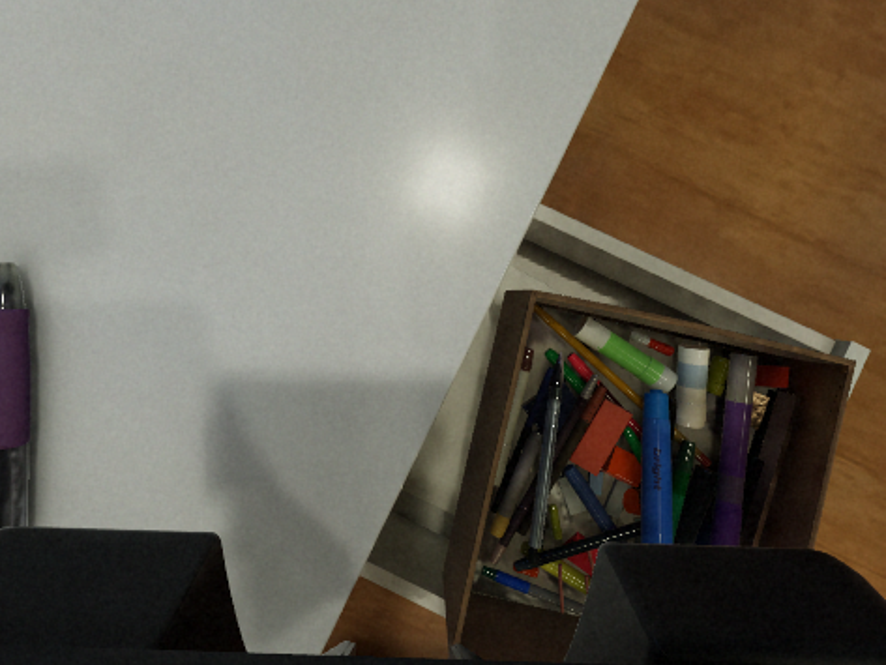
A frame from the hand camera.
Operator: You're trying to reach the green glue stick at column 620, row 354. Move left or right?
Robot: right
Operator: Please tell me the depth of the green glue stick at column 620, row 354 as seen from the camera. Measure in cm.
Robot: approx. 42.5 centimeters
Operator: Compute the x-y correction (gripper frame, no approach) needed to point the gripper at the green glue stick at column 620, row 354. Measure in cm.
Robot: 15.1 centimeters to the right, then 5.1 centimeters down
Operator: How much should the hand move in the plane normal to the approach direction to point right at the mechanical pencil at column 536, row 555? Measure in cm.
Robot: 8.9 centimeters to the right, then 18.0 centimeters down
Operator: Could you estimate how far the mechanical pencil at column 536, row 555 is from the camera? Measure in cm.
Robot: approx. 41.3 centimeters
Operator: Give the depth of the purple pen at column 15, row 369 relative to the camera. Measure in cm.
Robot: approx. 17.3 centimeters
